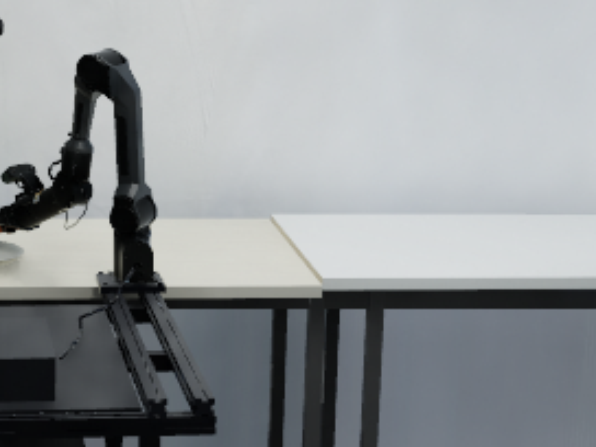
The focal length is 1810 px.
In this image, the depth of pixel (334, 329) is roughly 13.7 feet.
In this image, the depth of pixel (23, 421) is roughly 8.8 feet.
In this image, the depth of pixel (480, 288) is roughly 11.9 feet.
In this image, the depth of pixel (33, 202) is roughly 11.5 feet.
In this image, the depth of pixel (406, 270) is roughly 12.0 feet.
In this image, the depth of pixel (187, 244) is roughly 12.9 feet.
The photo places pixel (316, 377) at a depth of 12.1 feet.
